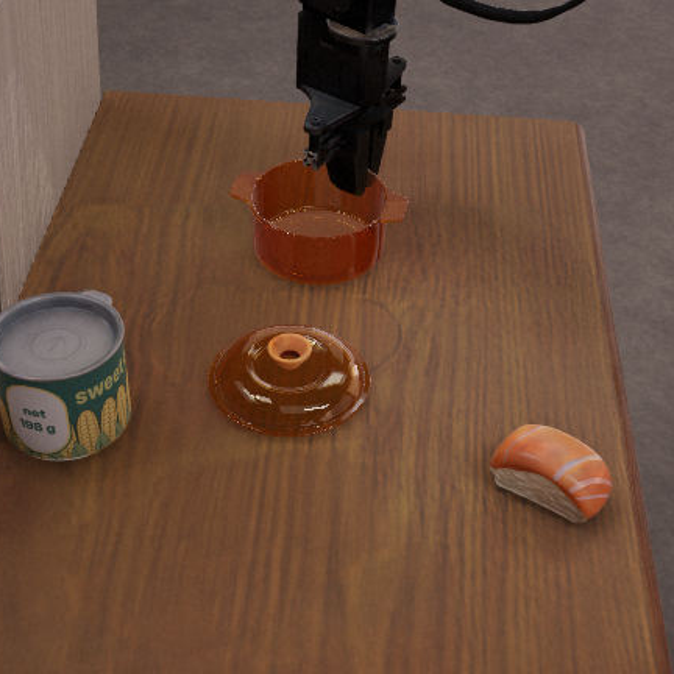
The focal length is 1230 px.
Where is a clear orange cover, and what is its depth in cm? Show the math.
Pixel: (276, 367)
Edge pixels: (207, 379), (370, 379)
Size in the image = 370 - 207 = 163 px
Real size: about 8.8 cm
Depth = focal length * real size / size in the image = 1230 * 8.8 / 163 = 66.4 cm
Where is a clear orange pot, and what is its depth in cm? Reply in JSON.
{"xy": [342, 225], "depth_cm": 77.9}
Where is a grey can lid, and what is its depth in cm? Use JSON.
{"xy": [36, 325], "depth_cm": 62.1}
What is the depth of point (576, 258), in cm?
77.1
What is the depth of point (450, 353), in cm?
69.7
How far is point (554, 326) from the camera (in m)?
0.720
